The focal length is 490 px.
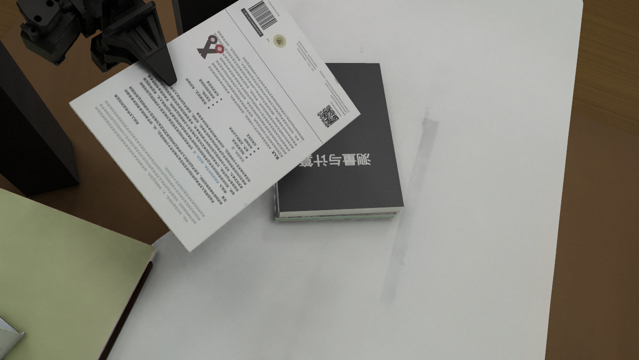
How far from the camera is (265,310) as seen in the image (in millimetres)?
676

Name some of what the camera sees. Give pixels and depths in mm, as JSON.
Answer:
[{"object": "white book", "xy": [205, 128], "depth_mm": 518}]

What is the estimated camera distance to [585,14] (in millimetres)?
1983

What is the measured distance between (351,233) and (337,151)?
12.4cm

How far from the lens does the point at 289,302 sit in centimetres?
68.5

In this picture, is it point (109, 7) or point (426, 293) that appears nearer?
point (109, 7)

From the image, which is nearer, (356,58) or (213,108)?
(213,108)

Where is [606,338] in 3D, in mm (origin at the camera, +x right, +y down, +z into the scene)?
(861, 475, 1473)

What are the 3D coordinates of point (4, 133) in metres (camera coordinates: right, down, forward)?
(-0.699, -0.103, 1.090)

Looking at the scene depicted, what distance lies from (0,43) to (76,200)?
1.669 feet

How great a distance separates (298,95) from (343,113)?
59 millimetres

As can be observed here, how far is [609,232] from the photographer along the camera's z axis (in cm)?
161.4

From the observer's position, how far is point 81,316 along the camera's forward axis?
624 millimetres

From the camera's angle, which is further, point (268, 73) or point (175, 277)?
point (175, 277)

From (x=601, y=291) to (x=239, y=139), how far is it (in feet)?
4.734

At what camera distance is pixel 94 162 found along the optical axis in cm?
145.1

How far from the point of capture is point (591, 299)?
1515mm

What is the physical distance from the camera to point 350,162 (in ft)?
2.417
